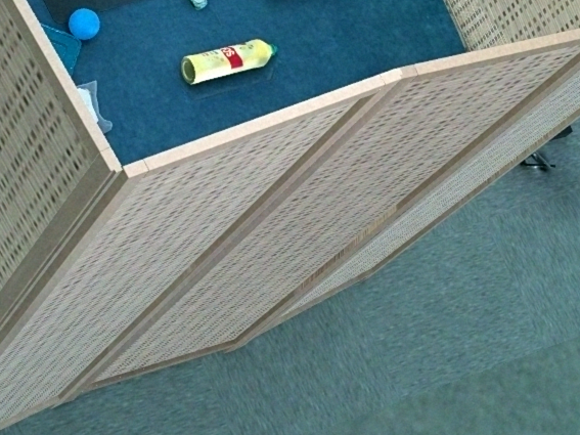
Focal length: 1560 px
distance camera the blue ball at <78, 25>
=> approximately 3.18 m
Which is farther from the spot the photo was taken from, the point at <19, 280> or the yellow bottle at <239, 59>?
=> the yellow bottle at <239, 59>
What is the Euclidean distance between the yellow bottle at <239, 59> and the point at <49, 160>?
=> approximately 1.18 m
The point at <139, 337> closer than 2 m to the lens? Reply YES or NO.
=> NO
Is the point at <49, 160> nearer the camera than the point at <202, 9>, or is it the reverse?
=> the point at <49, 160>
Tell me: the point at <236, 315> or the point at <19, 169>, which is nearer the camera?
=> the point at <19, 169>
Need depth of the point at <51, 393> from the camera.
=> approximately 3.55 m
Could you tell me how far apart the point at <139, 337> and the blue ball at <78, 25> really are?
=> approximately 0.67 m
